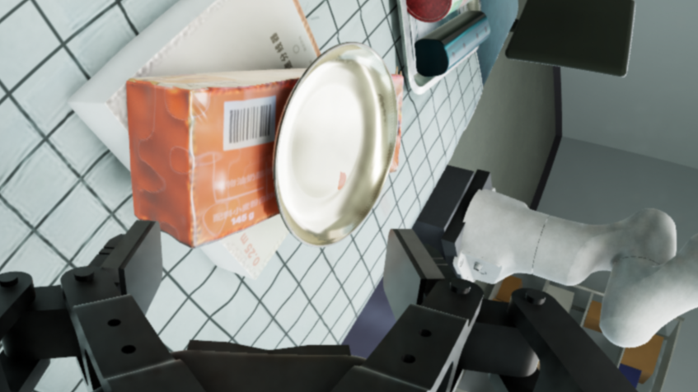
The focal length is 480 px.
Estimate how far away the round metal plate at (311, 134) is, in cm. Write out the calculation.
Real size ≈ 13.7 cm
Edge pixels: (309, 246), (360, 42)
Apparent size = √((360 - 309)² + (246 - 42)²) = 210 px
Distance = focal length × real size / apparent size = 480 × 13.7 / 210 = 31.3 cm
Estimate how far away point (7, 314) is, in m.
0.089
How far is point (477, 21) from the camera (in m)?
0.609
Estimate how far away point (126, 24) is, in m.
0.296
